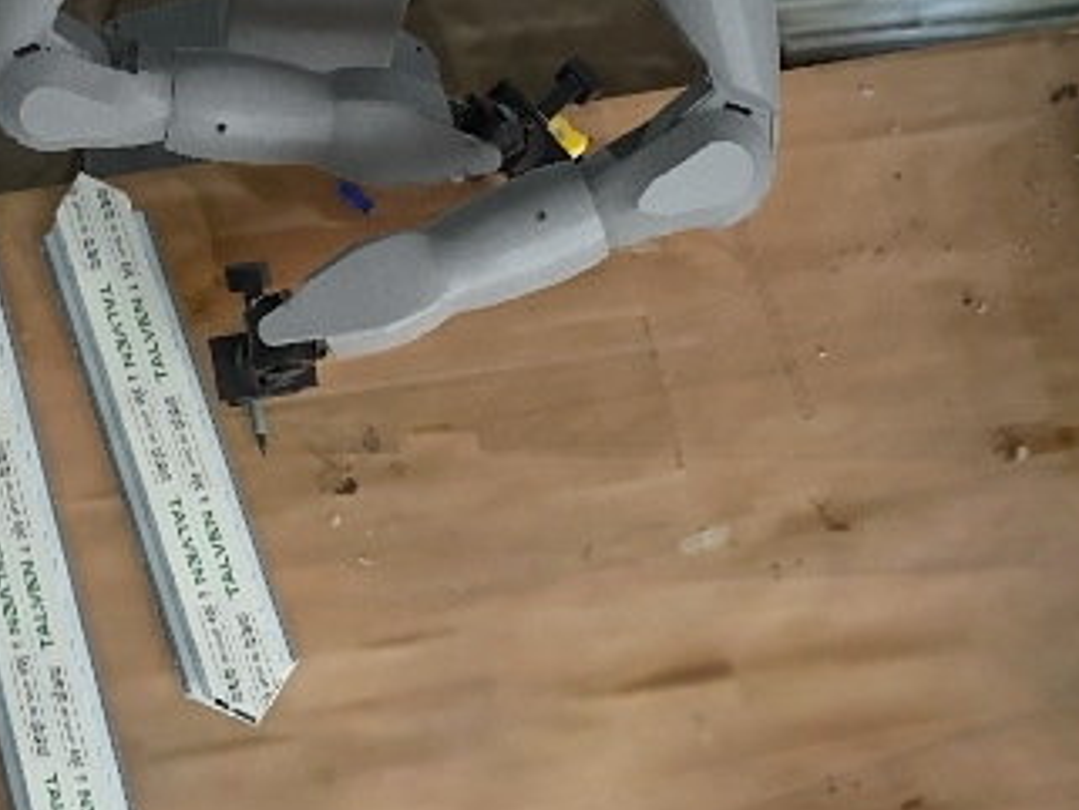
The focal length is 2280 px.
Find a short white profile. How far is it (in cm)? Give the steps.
Pixel: (240, 606)
Endpoints: (76, 182), (257, 725)
Apparent size = √((257 - 76)² + (725 - 182)²) = 572 px
Physical size ≈ 61.0 cm
Distance from the camera = focal length · physical size / apparent size = 2280 · 61.0 / 572 = 243.1 cm
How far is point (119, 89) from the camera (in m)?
2.16
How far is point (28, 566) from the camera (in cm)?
229.9
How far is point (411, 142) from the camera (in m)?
2.22
